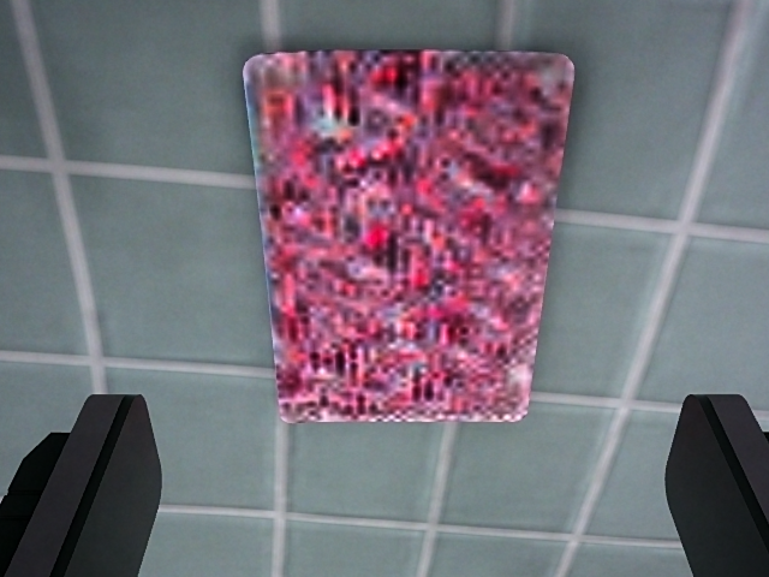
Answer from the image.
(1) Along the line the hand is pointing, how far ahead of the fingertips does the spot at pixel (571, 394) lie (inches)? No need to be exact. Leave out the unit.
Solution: 2
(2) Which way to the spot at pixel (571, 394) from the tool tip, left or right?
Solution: right
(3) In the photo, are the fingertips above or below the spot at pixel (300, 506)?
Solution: Above.
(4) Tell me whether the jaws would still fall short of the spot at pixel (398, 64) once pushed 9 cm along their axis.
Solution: No.
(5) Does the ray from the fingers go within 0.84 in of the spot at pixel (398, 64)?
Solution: No.
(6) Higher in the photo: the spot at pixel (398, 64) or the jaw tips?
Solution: The spot at pixel (398, 64).
